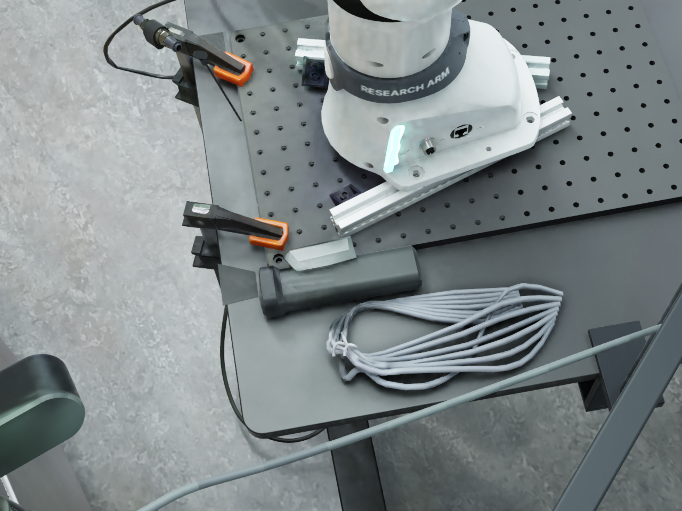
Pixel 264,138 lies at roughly 112 cm from the camera.
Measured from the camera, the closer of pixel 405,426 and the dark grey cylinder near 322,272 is the dark grey cylinder near 322,272.
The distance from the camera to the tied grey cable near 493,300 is 103 cm.
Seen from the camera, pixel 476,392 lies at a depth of 58 cm.
